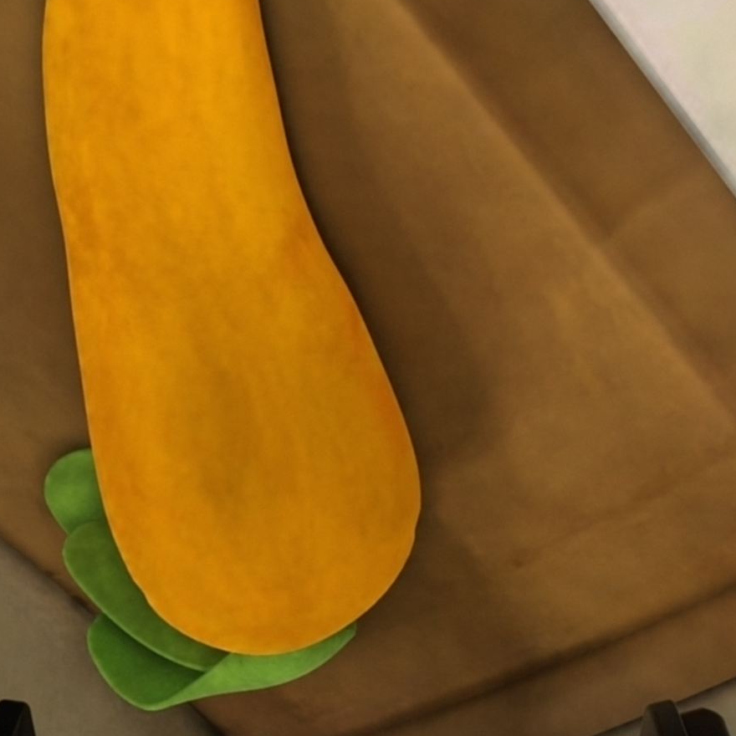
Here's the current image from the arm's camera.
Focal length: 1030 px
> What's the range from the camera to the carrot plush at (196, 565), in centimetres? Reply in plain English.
Its depth is about 12.8 cm.
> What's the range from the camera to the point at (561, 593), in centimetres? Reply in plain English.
Its depth is about 16.9 cm.
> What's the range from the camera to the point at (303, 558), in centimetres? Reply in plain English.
Its depth is about 12.8 cm.
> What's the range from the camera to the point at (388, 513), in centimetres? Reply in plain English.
Its depth is about 13.2 cm.
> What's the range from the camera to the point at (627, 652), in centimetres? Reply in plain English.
Its depth is about 16.9 cm.
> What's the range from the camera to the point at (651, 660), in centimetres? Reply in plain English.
Its depth is about 16.7 cm.
